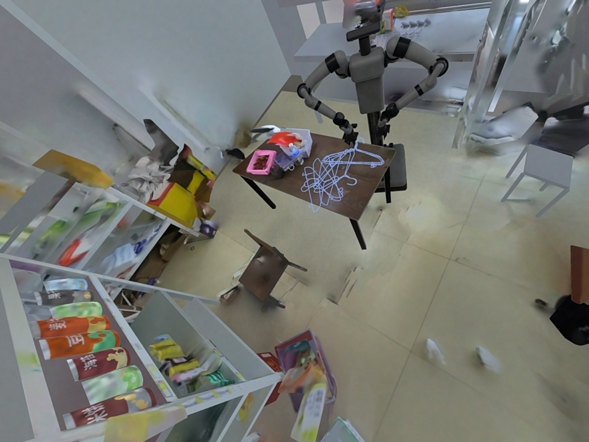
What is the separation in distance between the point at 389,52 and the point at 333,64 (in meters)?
0.299

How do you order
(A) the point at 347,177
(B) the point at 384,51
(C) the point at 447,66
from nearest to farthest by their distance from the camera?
(C) the point at 447,66, (B) the point at 384,51, (A) the point at 347,177

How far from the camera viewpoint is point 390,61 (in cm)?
138.2

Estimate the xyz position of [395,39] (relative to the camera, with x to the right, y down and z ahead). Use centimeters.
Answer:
(53.0, -94.9, 123.9)

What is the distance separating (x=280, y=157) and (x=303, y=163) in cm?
21.7

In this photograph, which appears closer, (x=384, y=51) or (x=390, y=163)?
(x=384, y=51)

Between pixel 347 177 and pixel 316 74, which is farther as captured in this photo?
pixel 347 177

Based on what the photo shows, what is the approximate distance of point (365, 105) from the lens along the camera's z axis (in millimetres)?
1668

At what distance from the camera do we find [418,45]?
123.2cm

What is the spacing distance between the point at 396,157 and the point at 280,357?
2.071 m

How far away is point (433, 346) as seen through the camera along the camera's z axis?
5.579ft

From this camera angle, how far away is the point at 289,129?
2.027 meters

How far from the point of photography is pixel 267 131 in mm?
2255

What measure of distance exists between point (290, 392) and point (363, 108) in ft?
7.067

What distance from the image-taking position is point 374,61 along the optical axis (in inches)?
53.86

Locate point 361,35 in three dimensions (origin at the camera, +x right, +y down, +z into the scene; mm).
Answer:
(366, -1007, 1286)

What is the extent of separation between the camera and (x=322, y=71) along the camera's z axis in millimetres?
1412
